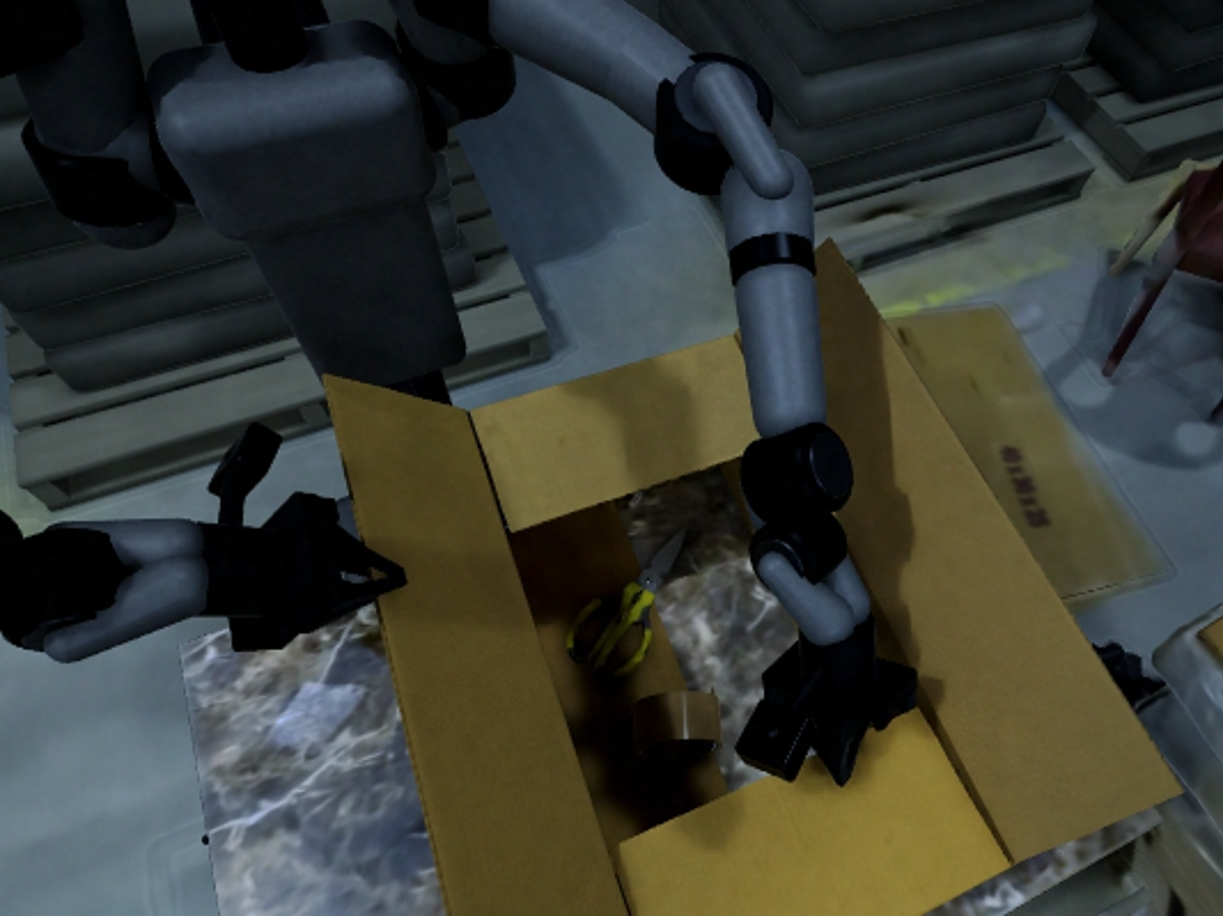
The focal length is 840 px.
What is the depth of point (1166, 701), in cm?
135.0
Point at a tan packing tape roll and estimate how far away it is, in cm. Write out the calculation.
Position in the image: (684, 712)
Opposite edges: (633, 729), (720, 719)
Apparent size = sqrt((720 - 633)^2 + (729 - 719)^2) = 88 px
Real size: about 8.8 cm
Distance = focal length * real size / apparent size = 840 * 8.8 / 88 = 84.0 cm
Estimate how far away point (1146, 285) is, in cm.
200.5
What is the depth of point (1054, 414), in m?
2.147
